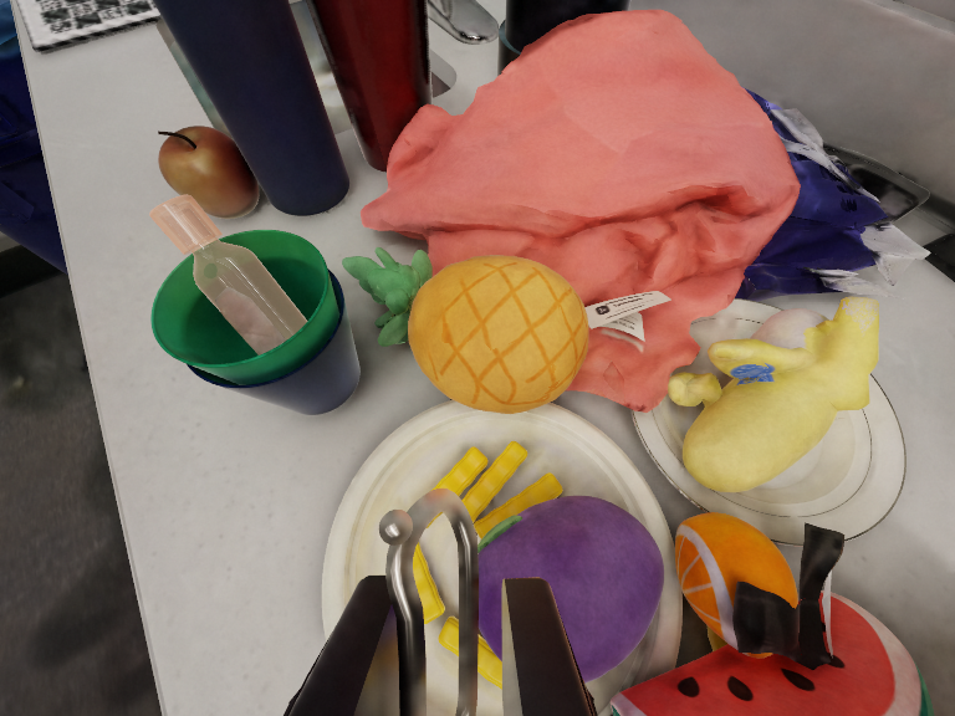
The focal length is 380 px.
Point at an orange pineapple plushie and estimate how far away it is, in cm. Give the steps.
Pixel: (463, 343)
Edges: (474, 408), (512, 256)
Apparent size = sqrt((512 - 474)^2 + (408 - 256)^2) = 157 px
Real size ≈ 8.1 cm
Distance from the camera = focal length * real size / apparent size = 380 * 8.1 / 157 = 19.6 cm
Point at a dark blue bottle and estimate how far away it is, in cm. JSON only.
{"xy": [246, 72], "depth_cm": 23.6}
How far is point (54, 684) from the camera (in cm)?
87.2
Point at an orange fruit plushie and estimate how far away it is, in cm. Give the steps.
Pixel: (752, 603)
Edges: (747, 655), (761, 532)
Apparent size = sqrt((761 - 747)^2 + (655 - 532)^2) = 124 px
Real size ≈ 4.9 cm
Distance from the camera = focal length * real size / apparent size = 380 * 4.9 / 124 = 15.0 cm
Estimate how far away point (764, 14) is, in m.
0.352
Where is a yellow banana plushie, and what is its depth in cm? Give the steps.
Pixel: (782, 425)
Edges: (756, 330), (812, 448)
Apparent size = sqrt((812 - 756)^2 + (448 - 330)^2) = 131 px
Real size ≈ 6.9 cm
Distance from the camera = focal length * real size / apparent size = 380 * 6.9 / 131 = 20.0 cm
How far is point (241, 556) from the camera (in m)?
0.213
